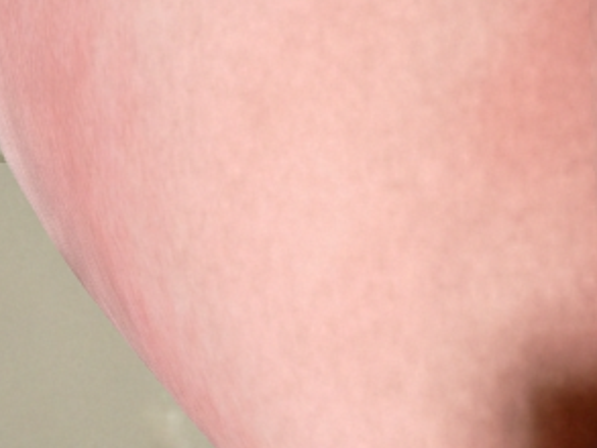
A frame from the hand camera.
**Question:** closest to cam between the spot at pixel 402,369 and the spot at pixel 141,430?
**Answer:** The nearer one is the spot at pixel 402,369.

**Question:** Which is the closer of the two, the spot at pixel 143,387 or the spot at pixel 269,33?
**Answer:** The spot at pixel 269,33 is closer to the camera.

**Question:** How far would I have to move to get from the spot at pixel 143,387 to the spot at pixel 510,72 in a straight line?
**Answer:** Close to 403 millimeters.

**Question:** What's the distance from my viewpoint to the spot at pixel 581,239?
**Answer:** Around 62 millimeters.

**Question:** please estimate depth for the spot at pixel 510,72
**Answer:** Estimated at 63 millimeters.

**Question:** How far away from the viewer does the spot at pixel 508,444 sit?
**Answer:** Around 61 millimeters.

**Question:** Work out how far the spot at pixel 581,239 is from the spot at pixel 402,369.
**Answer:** Looks like 14 millimeters.

